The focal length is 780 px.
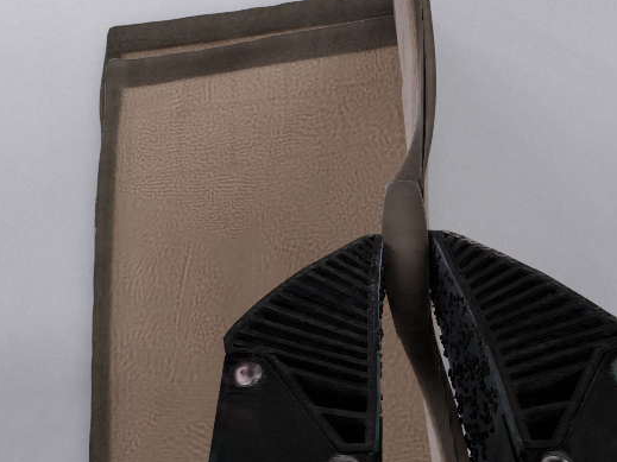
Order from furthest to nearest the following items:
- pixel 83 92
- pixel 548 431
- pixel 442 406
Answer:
pixel 83 92 → pixel 442 406 → pixel 548 431

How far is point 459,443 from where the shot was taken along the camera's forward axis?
17.3cm

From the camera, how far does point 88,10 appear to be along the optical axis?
441 mm

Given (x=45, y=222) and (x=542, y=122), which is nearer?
(x=542, y=122)

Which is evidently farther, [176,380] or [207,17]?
[207,17]

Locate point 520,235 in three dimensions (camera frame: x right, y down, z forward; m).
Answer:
(0.098, 0.002, 0.358)

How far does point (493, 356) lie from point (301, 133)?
26.7 cm

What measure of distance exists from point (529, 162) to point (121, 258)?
20.5cm

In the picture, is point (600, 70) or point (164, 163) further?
point (164, 163)

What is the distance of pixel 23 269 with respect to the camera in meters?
0.407

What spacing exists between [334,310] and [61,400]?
0.905ft

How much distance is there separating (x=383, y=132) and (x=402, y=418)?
0.442 feet

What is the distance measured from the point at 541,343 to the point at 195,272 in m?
0.264

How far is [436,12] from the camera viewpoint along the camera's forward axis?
15.60 inches

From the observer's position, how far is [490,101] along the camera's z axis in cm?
37.8

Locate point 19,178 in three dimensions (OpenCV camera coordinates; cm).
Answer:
(-15.5, -2.8, 42.1)

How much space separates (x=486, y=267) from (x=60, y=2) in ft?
1.207

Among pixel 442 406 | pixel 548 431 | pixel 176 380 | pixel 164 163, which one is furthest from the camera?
pixel 164 163

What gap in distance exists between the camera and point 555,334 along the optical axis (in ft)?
0.452

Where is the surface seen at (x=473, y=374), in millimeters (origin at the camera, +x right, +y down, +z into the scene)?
(30, 26, 142)

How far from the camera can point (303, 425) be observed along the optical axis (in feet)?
0.394

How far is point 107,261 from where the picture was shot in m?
0.393

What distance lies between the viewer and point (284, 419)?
0.121 metres
